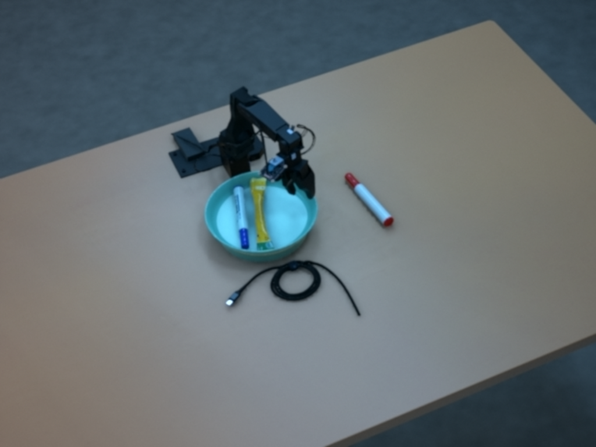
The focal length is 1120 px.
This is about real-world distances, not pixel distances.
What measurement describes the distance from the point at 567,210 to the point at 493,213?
124 millimetres

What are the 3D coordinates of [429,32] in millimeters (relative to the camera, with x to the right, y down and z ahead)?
(405, -586, 3440)

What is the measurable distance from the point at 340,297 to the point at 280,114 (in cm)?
45.4

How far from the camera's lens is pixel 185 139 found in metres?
1.999

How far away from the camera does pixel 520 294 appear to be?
68.72 inches

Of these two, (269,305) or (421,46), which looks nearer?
(269,305)

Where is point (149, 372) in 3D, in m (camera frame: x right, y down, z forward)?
(-0.222, 0.223, 1.675)

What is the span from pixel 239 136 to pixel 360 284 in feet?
1.090

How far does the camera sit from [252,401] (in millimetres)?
1631

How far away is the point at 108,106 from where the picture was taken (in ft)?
10.729

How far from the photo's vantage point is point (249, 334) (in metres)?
1.716

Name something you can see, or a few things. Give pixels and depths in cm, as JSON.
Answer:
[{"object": "coiled black cable", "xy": [276, 280], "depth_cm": 178.1}, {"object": "red-capped white marker", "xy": [388, 219], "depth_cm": 184.5}, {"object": "blue-capped white marker", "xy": [240, 189], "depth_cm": 187.3}, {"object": "yellow packet", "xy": [262, 243], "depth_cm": 179.5}]

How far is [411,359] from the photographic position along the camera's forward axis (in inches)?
65.74

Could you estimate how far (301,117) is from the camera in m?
2.058

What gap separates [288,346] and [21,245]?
502 mm

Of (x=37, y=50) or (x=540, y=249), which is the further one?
(x=37, y=50)

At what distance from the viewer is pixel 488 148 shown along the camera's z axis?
6.488 feet

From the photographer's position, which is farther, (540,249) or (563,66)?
(563,66)
